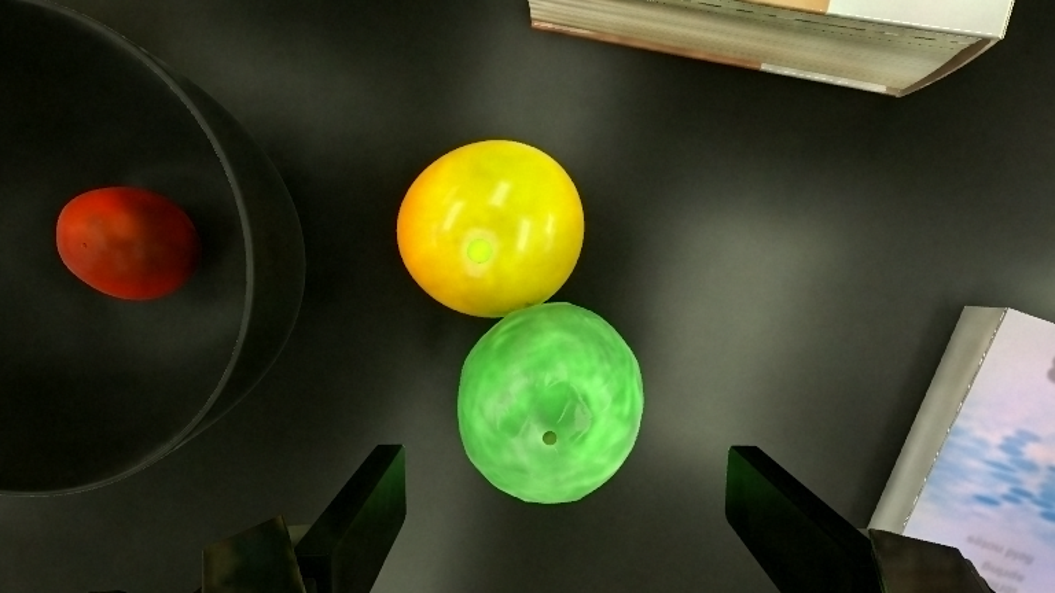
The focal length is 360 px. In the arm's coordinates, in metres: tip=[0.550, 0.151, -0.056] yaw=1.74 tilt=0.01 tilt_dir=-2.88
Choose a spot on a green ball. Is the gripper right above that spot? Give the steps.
Green ball: pixel (572, 367)
Going straight down, the gripper lands at: (558, 442)
Error right in the picture ≈ 0.005 m
Error up in the picture ≈ 0.023 m
Picture right, in the arm's axes = (cos(yaw), sin(yaw)) = (cos(1.74), sin(1.74)) = (-0.168, 0.986)
Picture up, in the arm's axes = (-sin(yaw), cos(yaw)) = (-0.986, -0.168)
Move = error right × picture right + error up × picture up = 0.005 × (-0.168, 0.986) + 0.023 × (-0.986, -0.168) = (-0.024, 0.001) m
Goal = tip + move = (0.550, 0.151) + (-0.024, 0.001) = (0.526, 0.152) m
Distance to move = √((-0.024)² + 0.001²) = 0.024 m
Lined up (within 0.02 m)? 0.024 ≥ 0.02, so no
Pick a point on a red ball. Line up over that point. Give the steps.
Red ball: pixel (150, 228)
Going straight down, the gripper lands at: (558, 442)
Error right in the picture ≈ -0.165 m
Error up in the picture ≈ 0.072 m
Picture right, in the arm's axes = (cos(yaw), sin(yaw)) = (cos(1.74), sin(1.74)) = (-0.168, 0.986)
Picture up, in the arm's axes = (-sin(yaw), cos(yaw)) = (-0.986, -0.168)
Move = error right × picture right + error up × picture up = -0.165 × (-0.168, 0.986) + 0.072 × (-0.986, -0.168) = (-0.043, -0.175) m
Goal = tip + move = (0.550, 0.151) + (-0.043, -0.175) = (0.507, -0.024) m
Distance to move = √((-0.043)² + (-0.175)²) = 0.180 m
Lined up to begin with (within 0.02 m)? 0.180 ≥ 0.02, so no
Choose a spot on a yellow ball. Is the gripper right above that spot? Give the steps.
Yellow ball: pixel (488, 206)
Going straight down, the gripper lands at: (558, 442)
Error right in the picture ≈ -0.023 m
Error up in the picture ≈ 0.077 m
Picture right, in the arm's axes = (cos(yaw), sin(yaw)) = (cos(1.74), sin(1.74)) = (-0.168, 0.986)
Picture up, in the arm's axes = (-sin(yaw), cos(yaw)) = (-0.986, -0.168)
Move = error right × picture right + error up × picture up = -0.023 × (-0.168, 0.986) + 0.077 × (-0.986, -0.168) = (-0.072, -0.036) m
Goal = tip + move = (0.550, 0.151) + (-0.072, -0.036) = (0.478, 0.115) m
Distance to move = √((-0.072)² + (-0.036)²) = 0.080 m
Lined up (within 0.02 m)? 0.080 ≥ 0.02, so no
